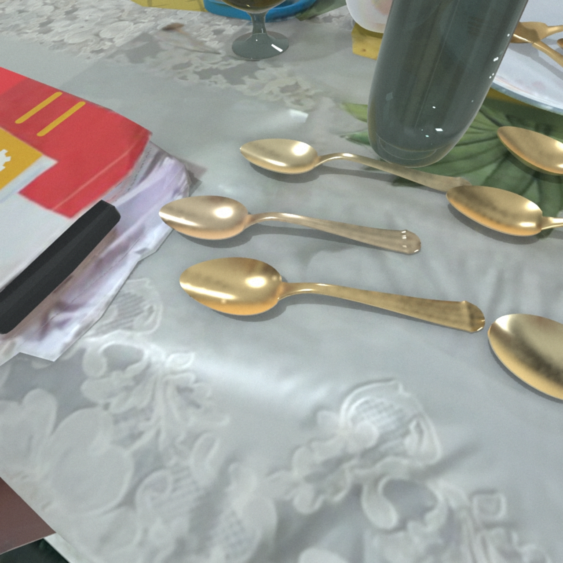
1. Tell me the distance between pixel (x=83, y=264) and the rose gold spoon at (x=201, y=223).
~6.9 centimeters
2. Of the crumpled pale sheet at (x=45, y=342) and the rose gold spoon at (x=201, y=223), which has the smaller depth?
the crumpled pale sheet
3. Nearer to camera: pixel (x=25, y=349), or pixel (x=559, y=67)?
pixel (x=25, y=349)
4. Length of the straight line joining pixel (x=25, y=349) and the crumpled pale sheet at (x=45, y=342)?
~1.0 centimeters
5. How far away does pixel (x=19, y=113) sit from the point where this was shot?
~21.4 centimeters
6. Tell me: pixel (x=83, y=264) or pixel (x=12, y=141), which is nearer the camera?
pixel (x=83, y=264)
